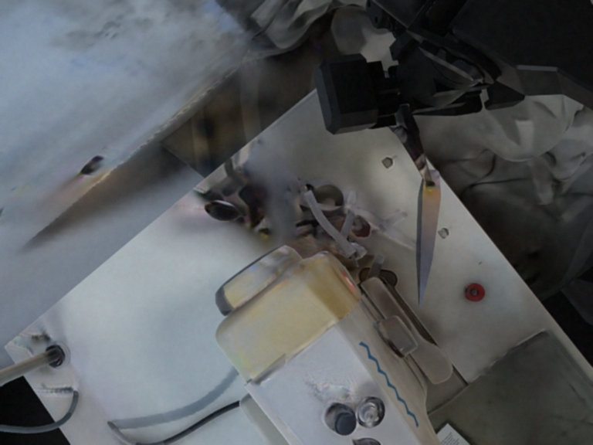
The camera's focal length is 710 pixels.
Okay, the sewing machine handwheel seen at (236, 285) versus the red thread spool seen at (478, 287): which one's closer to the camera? sewing machine handwheel
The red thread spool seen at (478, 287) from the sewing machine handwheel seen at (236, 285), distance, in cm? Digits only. 29.4
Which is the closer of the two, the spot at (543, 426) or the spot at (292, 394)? spot at (292, 394)
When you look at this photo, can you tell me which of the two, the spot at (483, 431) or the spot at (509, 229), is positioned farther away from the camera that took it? spot at (509, 229)
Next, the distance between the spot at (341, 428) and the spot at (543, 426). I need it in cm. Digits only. 29.3
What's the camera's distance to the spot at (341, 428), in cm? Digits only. 58.5
